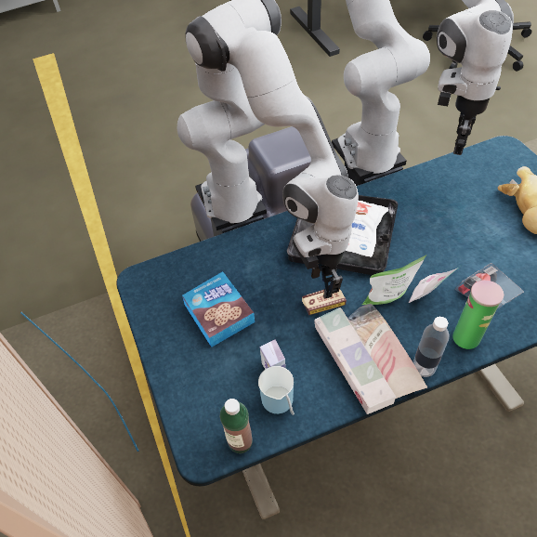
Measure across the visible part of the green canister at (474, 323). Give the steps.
Real size ≈ 6.6 cm
Endpoints: (460, 317), (486, 328)
Size in pixels = sqrt((486 - 460)^2 + (328 - 317)^2) = 28 px
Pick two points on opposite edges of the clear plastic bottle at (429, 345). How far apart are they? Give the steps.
Real size ≈ 5.6 cm
Endpoints: (420, 342), (443, 350)
Size in pixels = sqrt((443 - 420)^2 + (350 - 342)^2) = 24 px
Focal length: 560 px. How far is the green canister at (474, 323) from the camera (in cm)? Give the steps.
Depth = focal length * real size / size in pixels = 560 * 6.6 / 28 = 132.0 cm
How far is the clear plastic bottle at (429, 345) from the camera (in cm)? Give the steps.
Depth = focal length * real size / size in pixels = 560 * 5.6 / 24 = 130.7 cm
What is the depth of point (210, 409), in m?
1.414
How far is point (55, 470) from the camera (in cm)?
95.1
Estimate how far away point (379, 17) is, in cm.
152.6
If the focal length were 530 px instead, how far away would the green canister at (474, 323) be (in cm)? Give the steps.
Depth = focal length * real size / size in pixels = 530 * 6.6 / 28 = 124.9 cm
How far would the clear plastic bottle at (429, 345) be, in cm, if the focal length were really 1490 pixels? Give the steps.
Depth = focal length * real size / size in pixels = 1490 * 5.6 / 24 = 347.7 cm
